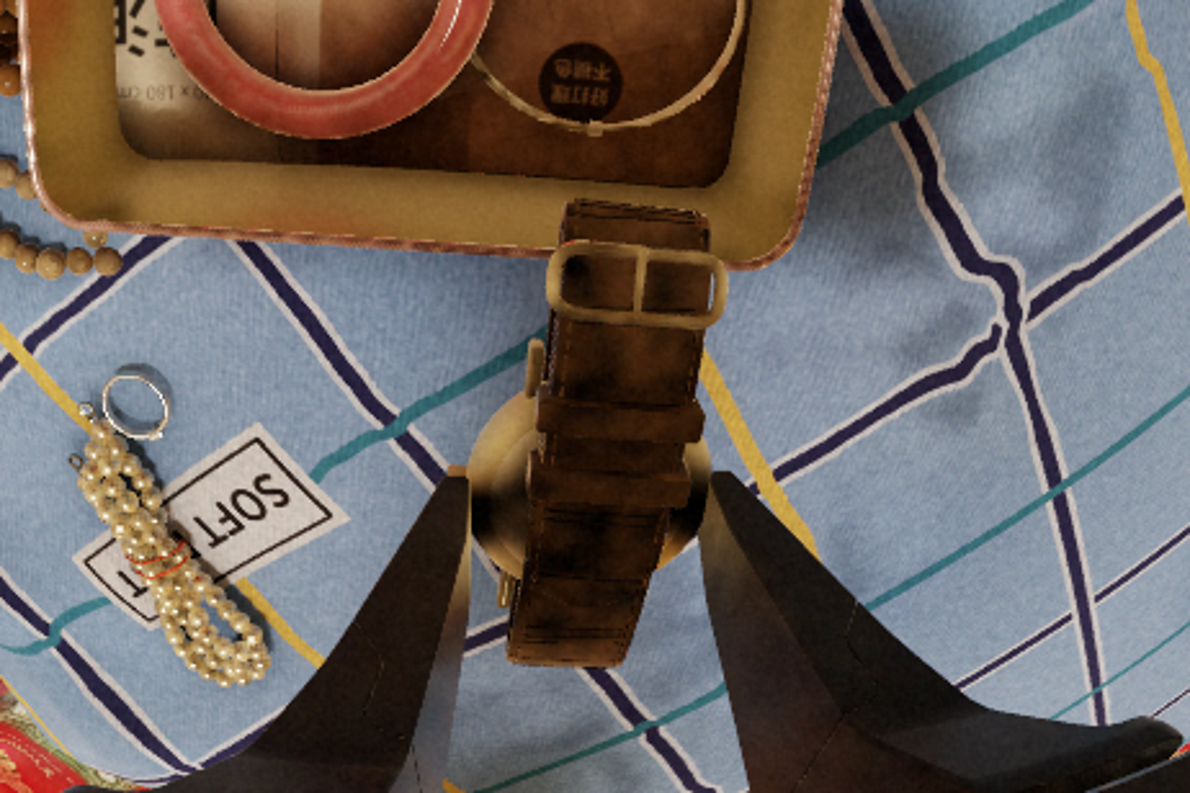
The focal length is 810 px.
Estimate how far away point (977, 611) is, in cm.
24.8
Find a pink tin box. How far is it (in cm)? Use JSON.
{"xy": [748, 209], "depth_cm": 17.3}
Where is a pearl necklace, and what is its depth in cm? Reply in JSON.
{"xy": [145, 539], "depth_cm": 22.5}
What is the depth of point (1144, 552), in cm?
24.0
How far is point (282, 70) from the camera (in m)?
0.182
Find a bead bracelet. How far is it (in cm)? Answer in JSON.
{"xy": [11, 240], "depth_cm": 19.3}
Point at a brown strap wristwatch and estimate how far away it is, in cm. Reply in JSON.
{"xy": [573, 536], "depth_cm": 10.4}
